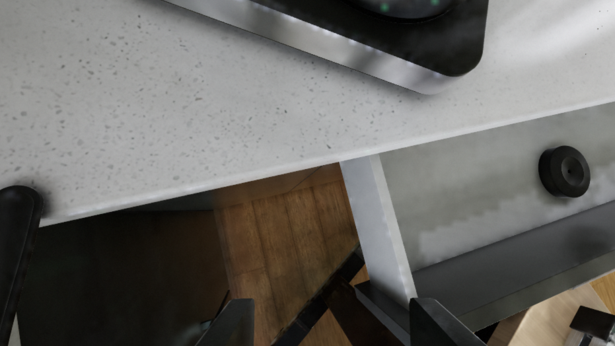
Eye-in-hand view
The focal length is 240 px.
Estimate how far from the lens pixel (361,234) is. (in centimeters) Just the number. 32.9
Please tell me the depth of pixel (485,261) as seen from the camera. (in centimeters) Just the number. 31.2
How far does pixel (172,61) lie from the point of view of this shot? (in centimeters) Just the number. 16.8
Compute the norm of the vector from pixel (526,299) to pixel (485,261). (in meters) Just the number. 0.086
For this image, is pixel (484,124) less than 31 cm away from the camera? yes
